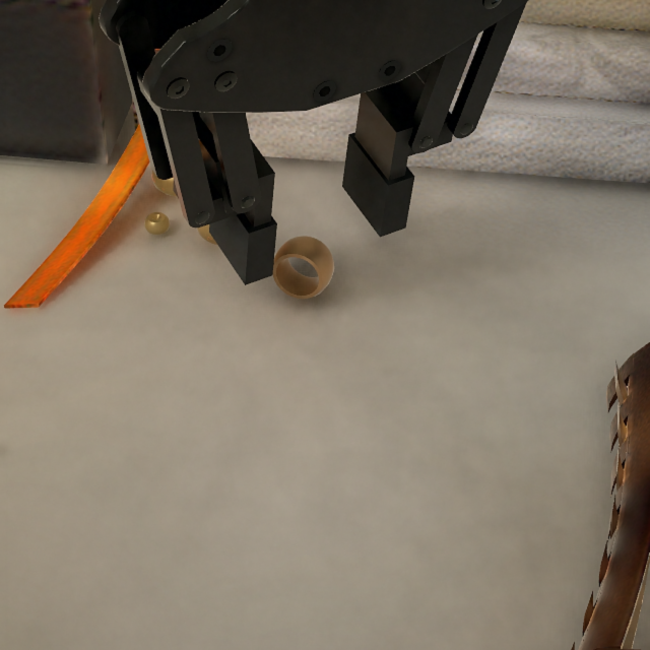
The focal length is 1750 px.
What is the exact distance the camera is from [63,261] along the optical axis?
408 mm

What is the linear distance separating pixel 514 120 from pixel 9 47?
124mm

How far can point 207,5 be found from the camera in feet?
1.115

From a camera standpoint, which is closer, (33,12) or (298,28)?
(298,28)

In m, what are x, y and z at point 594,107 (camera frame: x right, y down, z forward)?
(0.066, -0.054, 0.429)

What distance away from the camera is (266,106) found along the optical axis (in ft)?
1.114

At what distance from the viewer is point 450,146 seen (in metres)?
0.435

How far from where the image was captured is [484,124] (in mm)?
429

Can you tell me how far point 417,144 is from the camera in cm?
37.8

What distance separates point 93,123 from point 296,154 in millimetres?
51

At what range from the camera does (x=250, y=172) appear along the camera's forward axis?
0.356m

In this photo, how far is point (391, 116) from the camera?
377mm

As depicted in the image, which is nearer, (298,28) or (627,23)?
(298,28)

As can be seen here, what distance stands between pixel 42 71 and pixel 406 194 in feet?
0.328

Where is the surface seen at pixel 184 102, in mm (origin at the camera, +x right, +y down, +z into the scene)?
(-26, -42, 327)

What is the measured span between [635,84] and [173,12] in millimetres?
139

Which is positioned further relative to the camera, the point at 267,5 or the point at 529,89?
the point at 529,89
